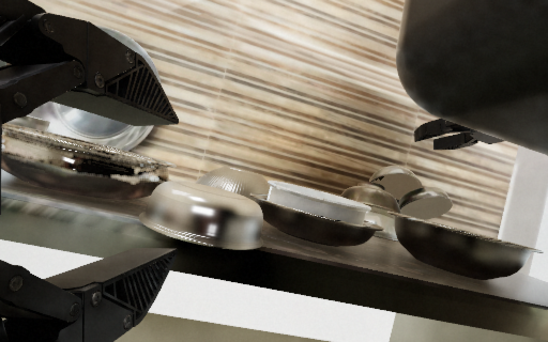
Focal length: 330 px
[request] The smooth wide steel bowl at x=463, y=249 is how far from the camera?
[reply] 391 mm
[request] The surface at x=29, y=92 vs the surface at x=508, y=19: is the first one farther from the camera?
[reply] Nope
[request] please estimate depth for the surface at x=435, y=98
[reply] 170 mm
